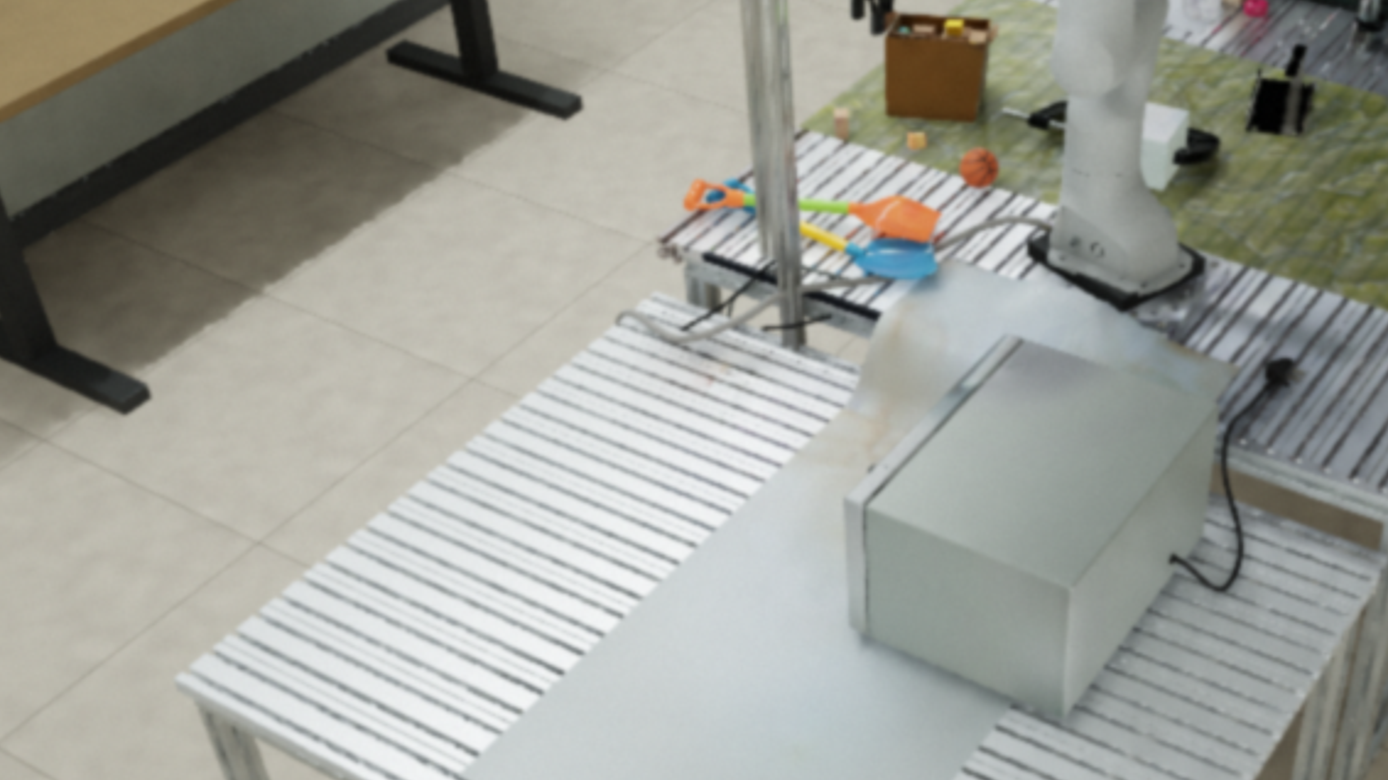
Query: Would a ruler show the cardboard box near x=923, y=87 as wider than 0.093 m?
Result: yes
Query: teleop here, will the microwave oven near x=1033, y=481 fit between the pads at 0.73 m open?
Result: yes
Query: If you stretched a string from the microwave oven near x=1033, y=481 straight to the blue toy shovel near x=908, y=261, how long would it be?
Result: 0.68 m
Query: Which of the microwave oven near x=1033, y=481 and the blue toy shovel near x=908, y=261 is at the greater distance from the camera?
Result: the blue toy shovel
